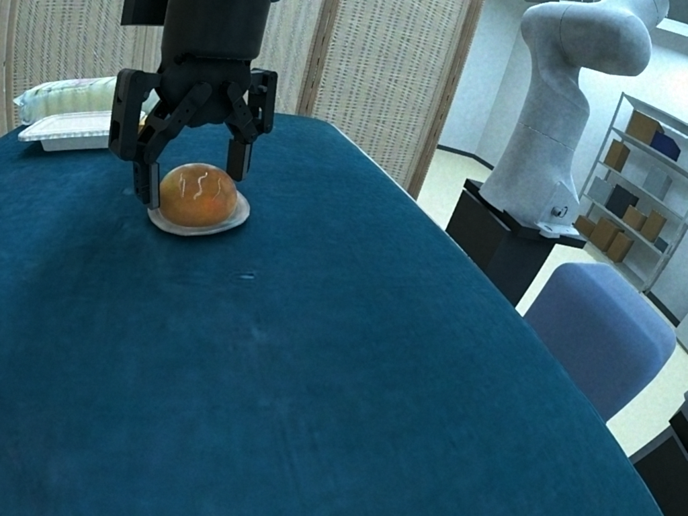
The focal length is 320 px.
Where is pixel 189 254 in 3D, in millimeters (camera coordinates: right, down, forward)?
(-114, -3, 221)

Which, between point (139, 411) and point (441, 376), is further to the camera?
point (441, 376)

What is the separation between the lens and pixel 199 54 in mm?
163

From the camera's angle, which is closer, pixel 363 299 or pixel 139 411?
pixel 139 411

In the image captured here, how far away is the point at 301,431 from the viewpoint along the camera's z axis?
0.137 metres

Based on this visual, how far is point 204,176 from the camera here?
23.5 centimetres

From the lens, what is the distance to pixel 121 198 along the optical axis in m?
0.257

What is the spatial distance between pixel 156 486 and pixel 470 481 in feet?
0.482

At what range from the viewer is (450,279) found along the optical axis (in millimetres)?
282

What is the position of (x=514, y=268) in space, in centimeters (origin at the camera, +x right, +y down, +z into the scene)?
(28.9, 1.8, 49.9)

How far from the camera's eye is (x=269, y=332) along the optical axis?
0.184 meters

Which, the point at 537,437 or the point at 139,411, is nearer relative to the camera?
the point at 139,411

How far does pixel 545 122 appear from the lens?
0.388 metres

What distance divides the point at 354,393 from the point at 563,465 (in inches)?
5.65

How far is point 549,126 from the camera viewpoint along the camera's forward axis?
0.387 m

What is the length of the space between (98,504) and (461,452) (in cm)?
17.5

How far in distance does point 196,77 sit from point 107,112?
350 mm
